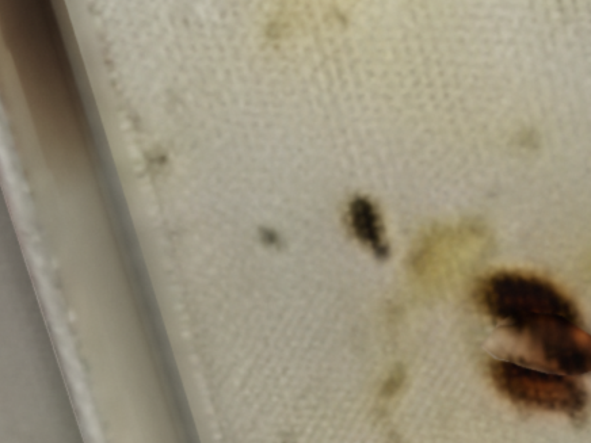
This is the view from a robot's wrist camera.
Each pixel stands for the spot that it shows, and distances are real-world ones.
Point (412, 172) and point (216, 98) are 3.8cm apart.
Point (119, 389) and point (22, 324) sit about 3.1cm from each other.
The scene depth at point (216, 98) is 27.6cm.
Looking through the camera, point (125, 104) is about 27.9cm away.
